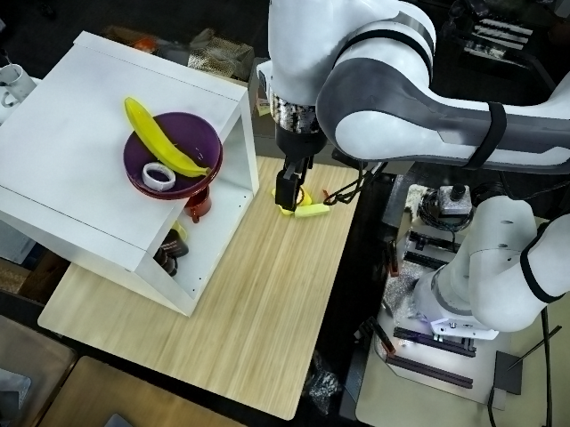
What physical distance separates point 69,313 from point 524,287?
1.012 metres

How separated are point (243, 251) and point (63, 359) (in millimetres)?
558

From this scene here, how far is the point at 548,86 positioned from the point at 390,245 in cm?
55.8

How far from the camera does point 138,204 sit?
678mm

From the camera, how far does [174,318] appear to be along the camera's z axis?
1003mm

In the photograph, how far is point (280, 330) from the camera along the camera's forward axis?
99.2cm

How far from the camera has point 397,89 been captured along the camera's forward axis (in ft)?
1.075

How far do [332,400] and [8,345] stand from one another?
3.919 ft

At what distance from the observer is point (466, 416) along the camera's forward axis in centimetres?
97.1

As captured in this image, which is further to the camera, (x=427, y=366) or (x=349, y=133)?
(x=427, y=366)

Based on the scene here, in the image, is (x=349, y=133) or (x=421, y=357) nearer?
(x=349, y=133)

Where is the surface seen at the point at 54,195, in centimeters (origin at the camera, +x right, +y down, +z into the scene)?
(-39.7, -3.2, 68.6)

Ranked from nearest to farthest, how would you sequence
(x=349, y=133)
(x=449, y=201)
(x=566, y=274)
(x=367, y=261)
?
1. (x=349, y=133)
2. (x=566, y=274)
3. (x=449, y=201)
4. (x=367, y=261)

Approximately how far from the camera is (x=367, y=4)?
375 millimetres

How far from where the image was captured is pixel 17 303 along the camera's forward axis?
1870mm

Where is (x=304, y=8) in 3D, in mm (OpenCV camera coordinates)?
(18, -190, 368)

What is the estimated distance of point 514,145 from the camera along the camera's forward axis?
0.343 m
